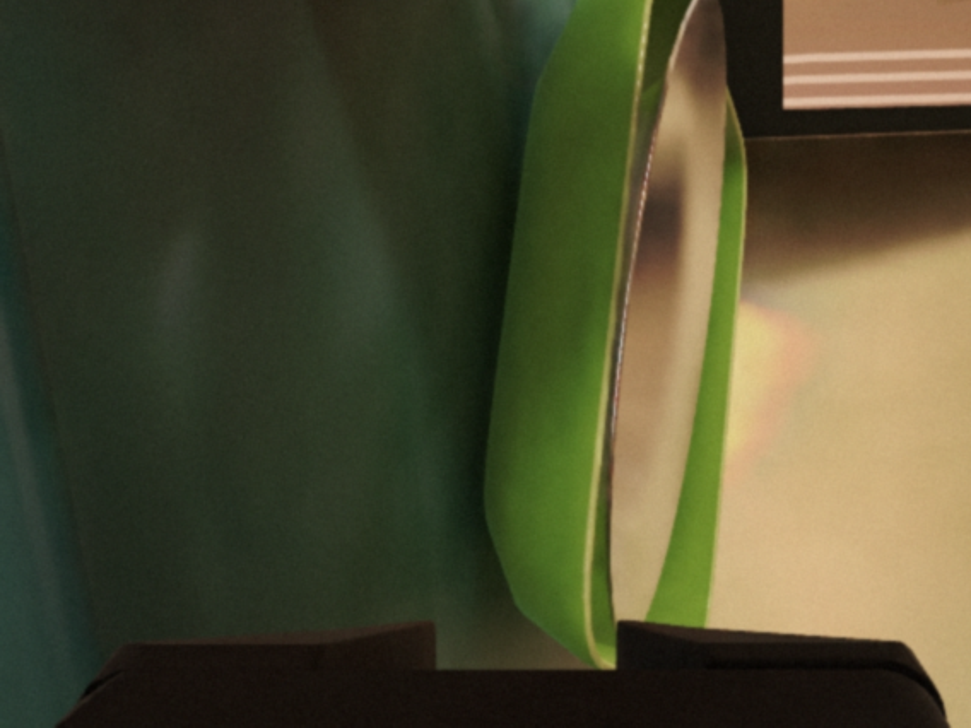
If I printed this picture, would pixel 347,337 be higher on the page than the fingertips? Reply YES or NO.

YES.

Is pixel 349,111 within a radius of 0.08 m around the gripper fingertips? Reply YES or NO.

NO.

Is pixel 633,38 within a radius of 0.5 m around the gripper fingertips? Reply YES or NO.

YES.

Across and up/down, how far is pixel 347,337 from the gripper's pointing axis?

Left by 0.040 m, up by 0.029 m.

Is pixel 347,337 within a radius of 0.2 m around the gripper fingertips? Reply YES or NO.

YES.

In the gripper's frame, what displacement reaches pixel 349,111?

Left by 0.038 m, up by 0.077 m, forward by 0.102 m.

